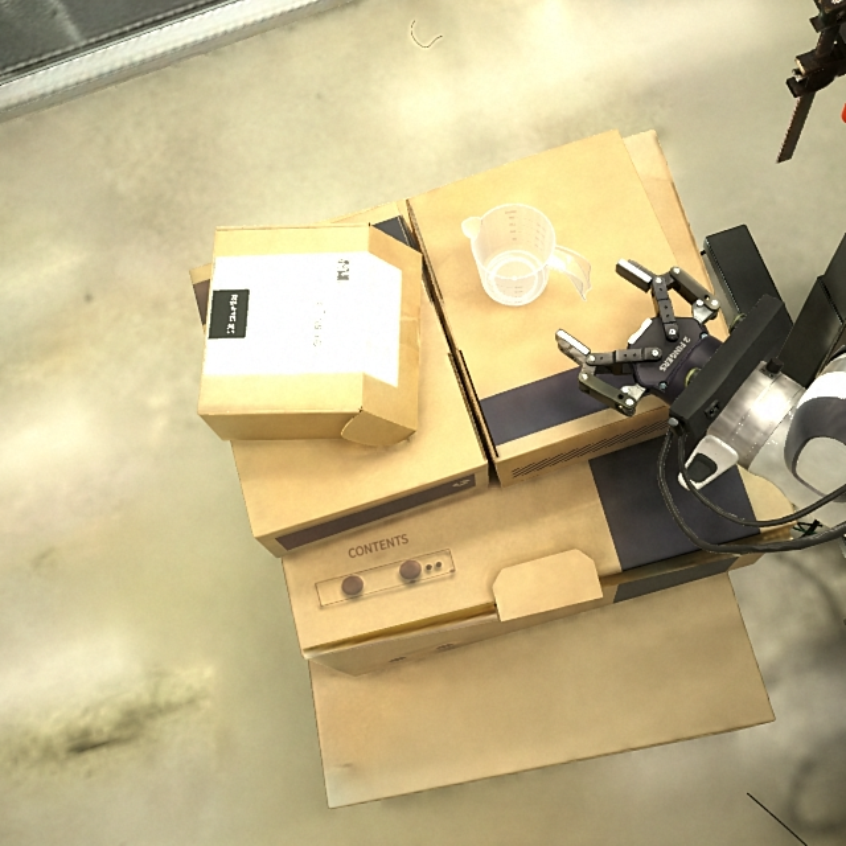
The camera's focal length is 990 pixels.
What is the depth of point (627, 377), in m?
0.995
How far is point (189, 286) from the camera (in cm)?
192.2
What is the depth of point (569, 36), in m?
1.986
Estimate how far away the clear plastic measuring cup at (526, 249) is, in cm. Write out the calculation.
True size ~ 9.7 cm
Opposite edges: (523, 205), (530, 301)
Size in the image = sqrt((530 - 523)**2 + (301 - 205)**2) = 96 px
Depth = focal length * true size / size in the image = 990 * 9.7 / 96 = 100.0 cm
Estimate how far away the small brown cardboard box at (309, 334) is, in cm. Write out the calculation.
True size ~ 21.5 cm
Opposite edges: (306, 438), (314, 223)
Size in the image = sqrt((314 - 306)**2 + (438 - 223)**2) = 215 px
Depth = focal length * true size / size in the image = 990 * 21.5 / 215 = 99.0 cm
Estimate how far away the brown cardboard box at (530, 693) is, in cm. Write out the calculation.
True size ~ 56.3 cm
Opposite edges: (318, 738), (751, 647)
Size in the image = sqrt((751 - 318)**2 + (738 - 647)**2) = 442 px
Depth = focal length * true size / size in the image = 990 * 56.3 / 442 = 126.1 cm
